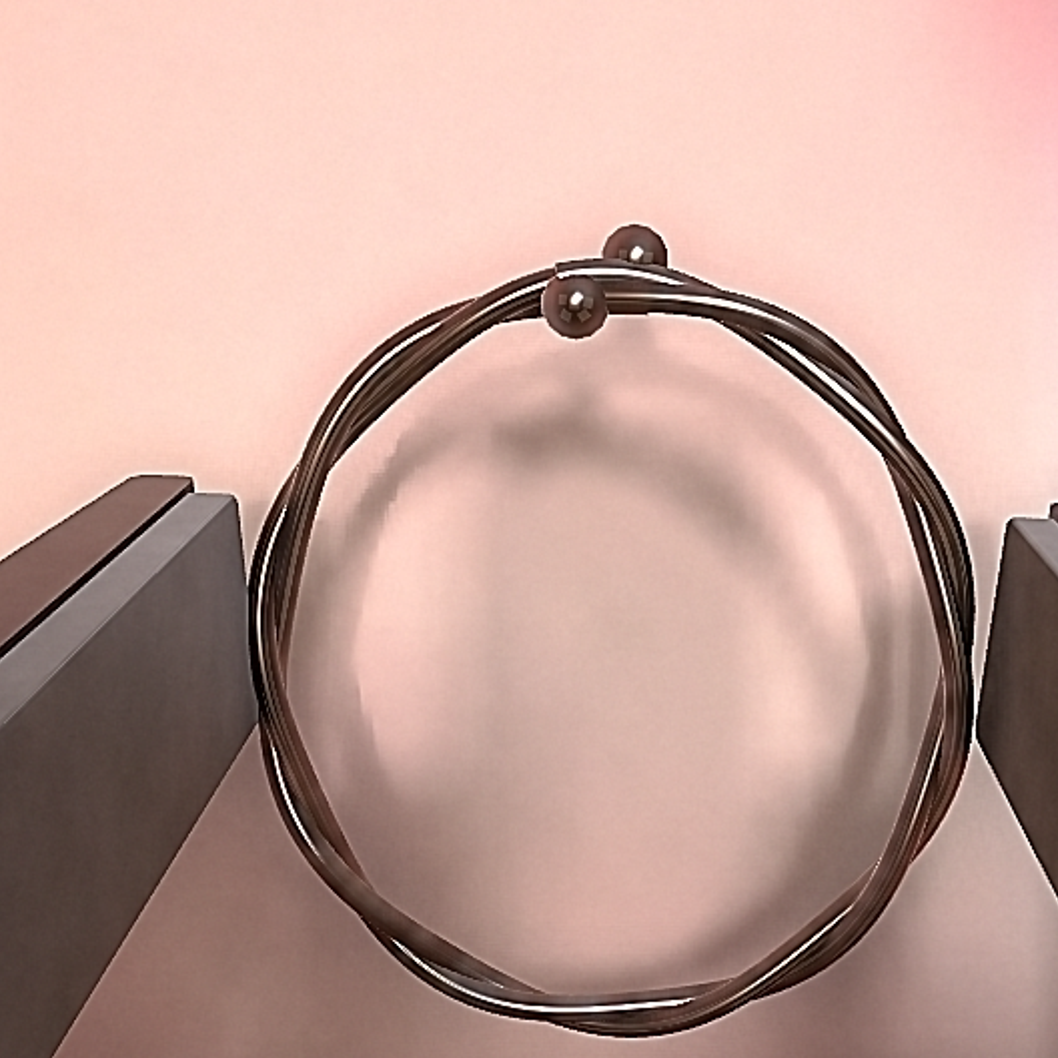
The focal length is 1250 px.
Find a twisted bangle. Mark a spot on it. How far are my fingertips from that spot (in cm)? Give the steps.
Where the fingertips would meet: pixel (622, 618), depth: about 9.0 cm
Twisted bangle: pixel (630, 1014), depth: about 9.6 cm
Ahead = object depth - fingertip depth = 9.6 - 9.0 = 0.6 cm
Right of the fingertips: about 0.0 cm
Down from the fingertips: about 3.0 cm
Straight-line distance = sqrt(ahead^2 + right^2 + down^2) = sqrt(0.6^2 + 0.0^2 + 3.0^2) = 3.1 cm
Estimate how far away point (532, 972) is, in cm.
11.8
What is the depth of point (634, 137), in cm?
11.2
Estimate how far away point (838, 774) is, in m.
0.119
